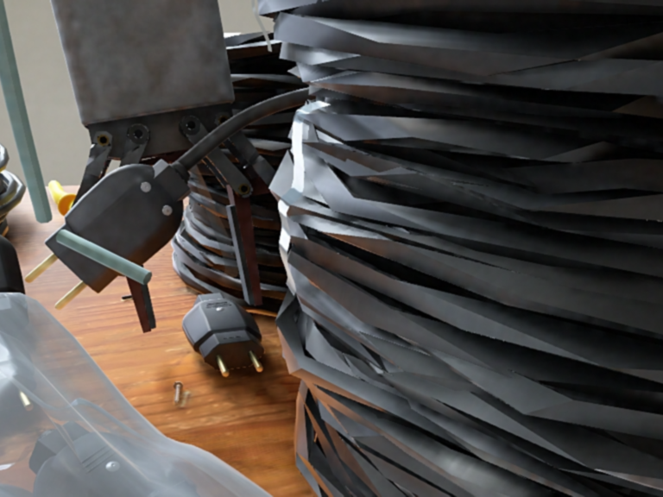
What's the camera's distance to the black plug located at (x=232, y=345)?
335 millimeters
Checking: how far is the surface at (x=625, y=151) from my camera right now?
129 millimeters
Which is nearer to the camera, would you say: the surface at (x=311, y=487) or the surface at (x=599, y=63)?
the surface at (x=599, y=63)
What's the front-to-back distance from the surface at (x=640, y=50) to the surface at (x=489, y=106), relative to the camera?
25 millimeters
